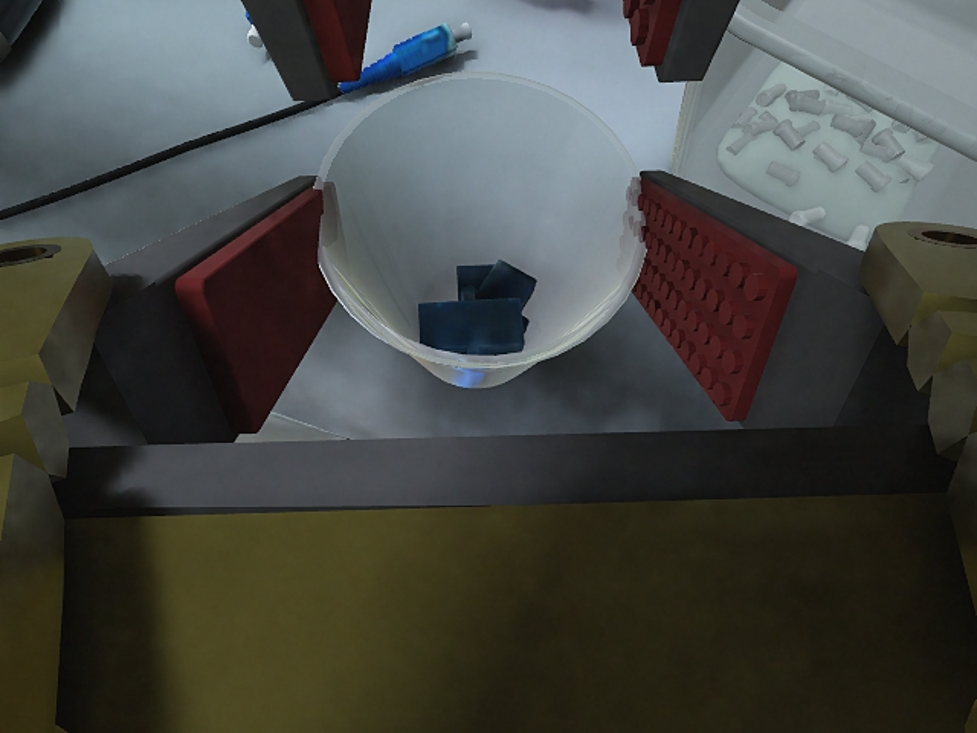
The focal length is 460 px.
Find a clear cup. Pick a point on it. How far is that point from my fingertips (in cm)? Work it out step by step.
Where the fingertips would meet: at (482, 224), depth ≈ 10.5 cm
Clear cup: at (513, 158), depth ≈ 11.5 cm
Forward = object depth - fingertip depth = 11.5 - 10.5 = 1.0 cm
Right of the fingertips ≈ 0.8 cm
Down from the fingertips ≈ -2.0 cm
Total distance = sqrt(forward^2 + right^2 + down^2) = sqrt(1.0^2 + 0.8^2 + (-2.0)^2) = 2.4 cm
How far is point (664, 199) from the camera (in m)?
0.081
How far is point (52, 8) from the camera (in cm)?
19.2
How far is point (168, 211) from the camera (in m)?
0.164
